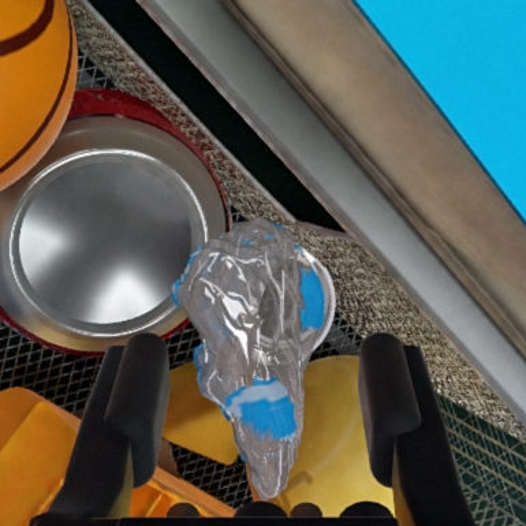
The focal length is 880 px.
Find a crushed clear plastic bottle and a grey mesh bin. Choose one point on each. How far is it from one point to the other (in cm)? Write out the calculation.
Crushed clear plastic bottle: pixel (258, 353), depth ≈ 18.1 cm
Grey mesh bin: pixel (249, 84), depth ≈ 16.6 cm
Gap in the image plane ≈ 5.2 cm
Depth gap = 18.1 - 16.6 = 1.5 cm
Total distance = sqrt(gap in the image plane^2 + depth gap^2) = sqrt(5.2^2 + 1.5^2) = 5.4 cm
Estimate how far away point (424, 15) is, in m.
0.092
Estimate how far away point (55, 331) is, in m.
0.202
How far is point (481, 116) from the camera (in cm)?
9.8
